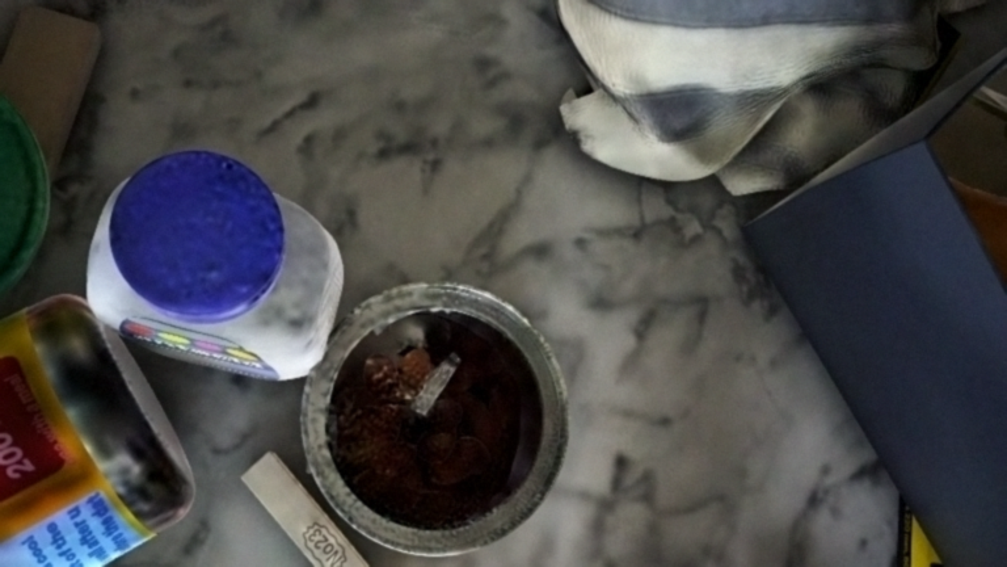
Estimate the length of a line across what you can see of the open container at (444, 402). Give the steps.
True size ≈ 8.6 cm
Opposite edges: (369, 538), (502, 300)
Size in the image = √((502 - 369)² + (538 - 300)²) = 273 px
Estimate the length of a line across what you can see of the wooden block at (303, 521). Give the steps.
True size ≈ 1.3 cm
Opposite edges: (288, 534), (319, 508)
Size in the image = √((319 - 288)² + (534 - 508)²) = 40 px
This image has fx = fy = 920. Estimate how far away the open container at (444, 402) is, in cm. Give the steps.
Distance from the camera = focal length × true size / size in the image = 920 × 8.6 / 273 = 29.0 cm
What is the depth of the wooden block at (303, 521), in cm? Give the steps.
Distance from the camera = focal length × true size / size in the image = 920 × 1.3 / 40 = 29.9 cm
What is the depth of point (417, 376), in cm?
32.2
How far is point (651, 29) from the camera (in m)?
0.33
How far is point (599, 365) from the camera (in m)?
0.37
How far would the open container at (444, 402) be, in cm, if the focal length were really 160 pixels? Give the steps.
Distance from the camera = focal length × true size / size in the image = 160 × 8.6 / 273 = 5.0 cm
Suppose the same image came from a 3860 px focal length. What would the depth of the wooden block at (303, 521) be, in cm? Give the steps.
Distance from the camera = focal length × true size / size in the image = 3860 × 1.3 / 40 = 125.5 cm
